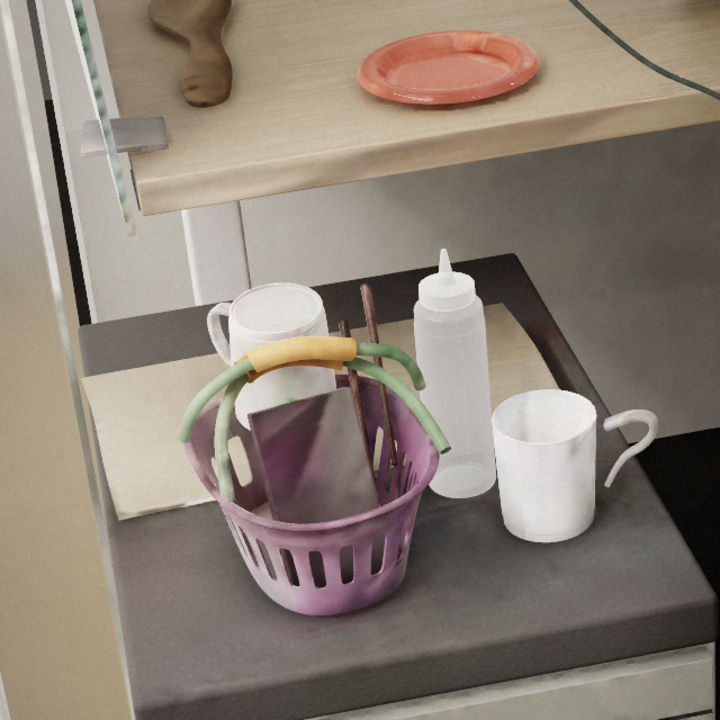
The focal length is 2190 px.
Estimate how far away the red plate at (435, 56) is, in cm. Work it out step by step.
Real size ≈ 14.0 cm
Edges: (357, 74), (538, 60)
Size in the image = sqrt((538 - 357)^2 + (74 - 60)^2) = 182 px
Distance from the camera = focal length * real size / size in the image = 2190 * 14.0 / 182 = 168.5 cm
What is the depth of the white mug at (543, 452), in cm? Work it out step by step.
Real size ≈ 10.7 cm
Edges: (543, 389), (543, 541)
Size in the image = 541 - 389 = 152 px
Distance from the camera = focal length * real size / size in the image = 2190 * 10.7 / 152 = 154.2 cm
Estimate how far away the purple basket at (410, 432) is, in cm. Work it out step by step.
Real size ≈ 18.7 cm
Edges: (265, 344), (398, 585)
Size in the image = sqrt((398 - 265)^2 + (585 - 344)^2) = 275 px
Distance from the camera = focal length * real size / size in the image = 2190 * 18.7 / 275 = 148.9 cm
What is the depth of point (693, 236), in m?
2.569
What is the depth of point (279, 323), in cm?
149.8
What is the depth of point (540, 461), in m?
1.479
